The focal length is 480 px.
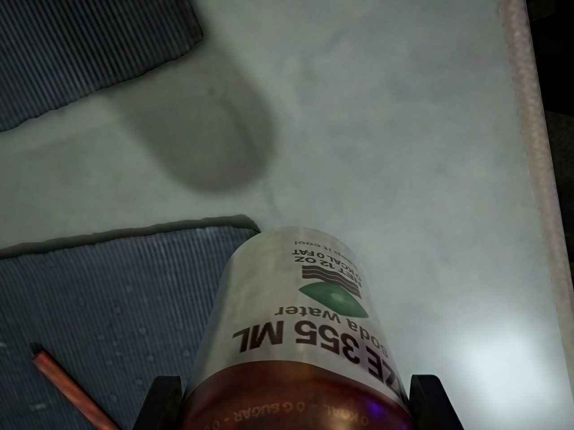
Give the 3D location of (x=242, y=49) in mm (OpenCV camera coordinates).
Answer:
(-23, -85, 247)

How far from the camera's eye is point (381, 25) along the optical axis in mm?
242

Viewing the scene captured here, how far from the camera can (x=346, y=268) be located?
17.7 centimetres

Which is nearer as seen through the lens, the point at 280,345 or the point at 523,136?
the point at 280,345

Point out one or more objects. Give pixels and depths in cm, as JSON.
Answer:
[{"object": "thin orange-brown rod", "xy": [55, 371], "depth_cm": 30.1}]

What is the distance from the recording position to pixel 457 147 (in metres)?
0.26

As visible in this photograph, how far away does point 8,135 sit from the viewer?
10.42 inches

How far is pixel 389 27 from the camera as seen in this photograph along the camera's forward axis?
0.24 m

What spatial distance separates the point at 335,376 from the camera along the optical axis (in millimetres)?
110

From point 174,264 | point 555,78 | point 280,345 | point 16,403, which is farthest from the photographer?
point 555,78

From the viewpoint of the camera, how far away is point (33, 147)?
26.6 centimetres

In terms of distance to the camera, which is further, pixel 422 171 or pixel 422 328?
pixel 422 328

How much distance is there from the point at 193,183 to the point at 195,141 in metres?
0.02

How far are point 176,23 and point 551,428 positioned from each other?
0.34 metres

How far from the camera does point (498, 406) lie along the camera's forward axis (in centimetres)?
31.1

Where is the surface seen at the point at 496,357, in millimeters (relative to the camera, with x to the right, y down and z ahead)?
(130, 89, 300)

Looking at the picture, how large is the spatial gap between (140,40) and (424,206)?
0.575 ft

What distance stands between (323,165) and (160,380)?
16.4 cm
